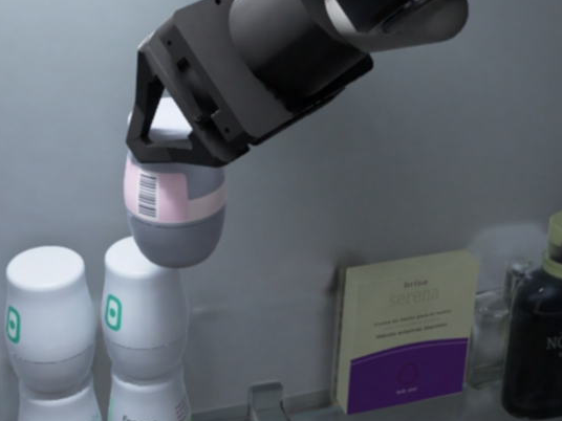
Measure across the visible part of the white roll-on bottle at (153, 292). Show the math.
Actual size ≈ 5.0 cm
Edge pixels: (103, 292), (185, 292)
Apparent size = 185 - 103 = 82 px
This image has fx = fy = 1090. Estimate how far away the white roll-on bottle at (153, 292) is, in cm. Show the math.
Distance from the camera = focal length * actual size / apparent size = 1090 * 5.0 / 82 = 66.5 cm
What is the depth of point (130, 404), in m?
0.682
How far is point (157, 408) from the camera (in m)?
0.683
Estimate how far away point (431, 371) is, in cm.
78.4
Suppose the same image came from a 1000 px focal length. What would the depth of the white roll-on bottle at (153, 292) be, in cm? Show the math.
Distance from the camera = focal length * actual size / apparent size = 1000 * 5.0 / 82 = 61.0 cm
